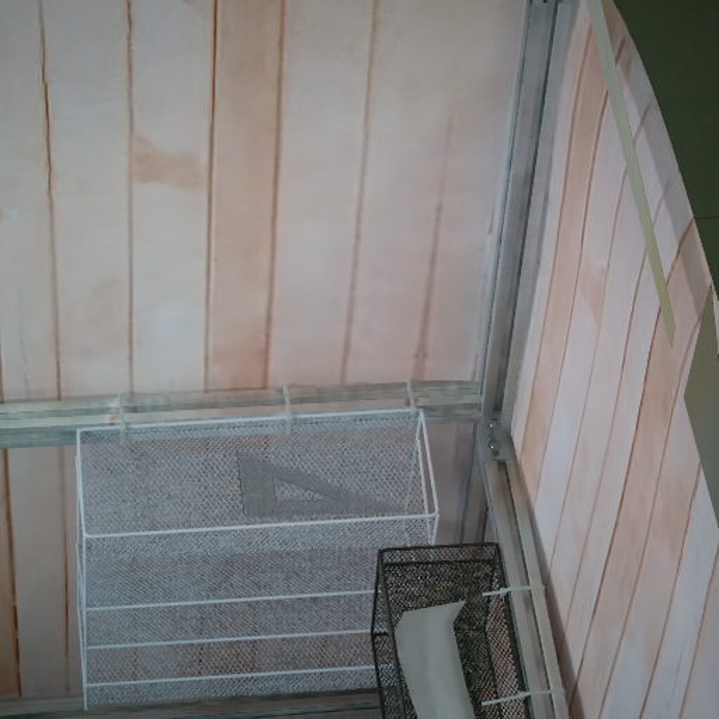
Tell me how far into the scene the grey set square @ column 260, row 490 sits, measured from the camera. Use a full sentence.
From where the picture was taken, the grey set square @ column 260, row 490 is about 2.59 meters away.

The white wire basket shelf @ column 363, row 590 from the spot at column 176, row 264, distance? Use a full sentence.
The white wire basket shelf @ column 363, row 590 and the spot at column 176, row 264 sit about 0.37 meters from each other.

What's the distance from my viewpoint to the black wire basket @ column 509, row 621? Use a full sentence.
The depth of the black wire basket @ column 509, row 621 is 2.53 meters.

What's the z-distance of the white wire basket shelf @ column 363, row 590 from the camera? Use a full sentence.
The scene depth at the white wire basket shelf @ column 363, row 590 is 2.62 meters.

depth of the spot at column 17, row 489
Use a full sentence.
Relative to the camera, the spot at column 17, row 489 sits at a depth of 2.70 meters.

Estimate the distance from the camera to the spot at column 242, row 72. Use a full sentence.
Seen from the camera, the spot at column 242, row 72 lies at a depth of 2.31 meters.

Judge whether the spot at column 587, row 115 lies more than 5 meters away from the camera. True or false?
False

